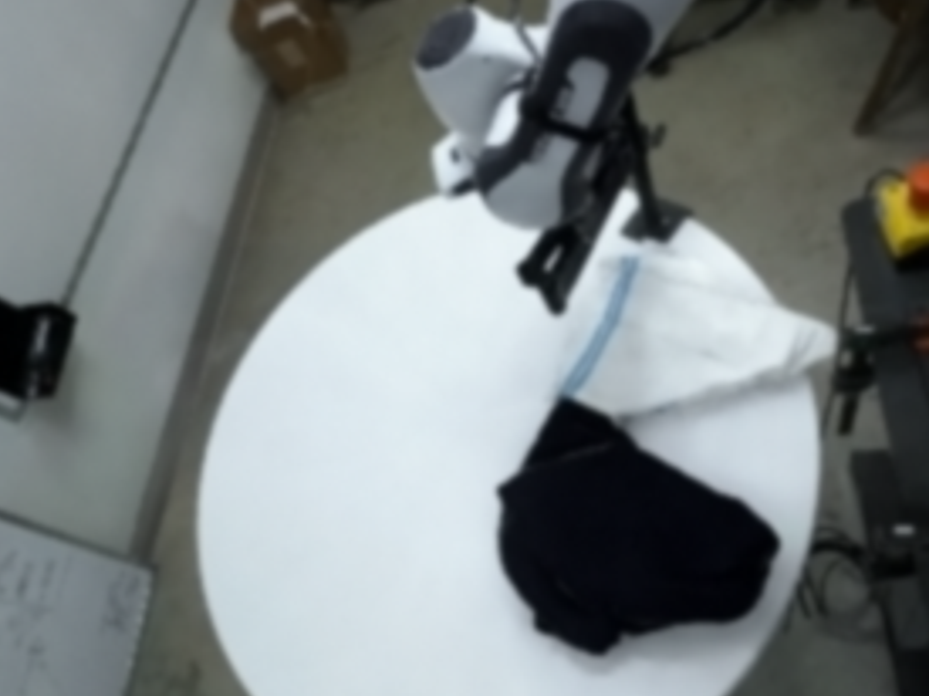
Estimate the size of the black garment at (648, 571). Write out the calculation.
Physical size: about 28.3 cm
Edge pixels: (503, 480), (729, 622)
Size in the image = sqrt((729 - 503)^2 + (622 - 480)^2) = 267 px
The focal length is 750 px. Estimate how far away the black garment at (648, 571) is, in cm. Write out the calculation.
Distance = focal length * physical size / size in the image = 750 * 28.3 / 267 = 79.5 cm
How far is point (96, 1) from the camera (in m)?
2.092
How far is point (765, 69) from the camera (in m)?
2.149
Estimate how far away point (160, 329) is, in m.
2.164
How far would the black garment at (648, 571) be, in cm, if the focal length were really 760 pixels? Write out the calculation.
Distance = focal length * physical size / size in the image = 760 * 28.3 / 267 = 80.6 cm
